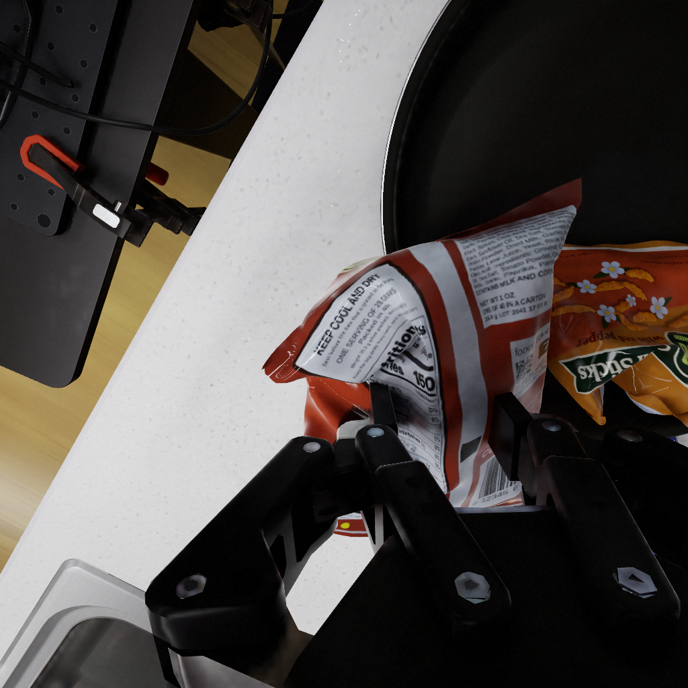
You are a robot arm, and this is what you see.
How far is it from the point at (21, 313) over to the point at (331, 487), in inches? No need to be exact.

About 16 in apart.

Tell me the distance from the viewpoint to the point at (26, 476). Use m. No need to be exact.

The depth is 1.39 m.

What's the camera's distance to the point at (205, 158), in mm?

Estimated at 1068 mm.

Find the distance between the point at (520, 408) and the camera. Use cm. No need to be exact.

Approximately 14 cm.

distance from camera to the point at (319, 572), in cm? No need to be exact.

Its depth is about 37 cm.

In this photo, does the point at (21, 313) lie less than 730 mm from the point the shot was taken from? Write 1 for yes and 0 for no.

1

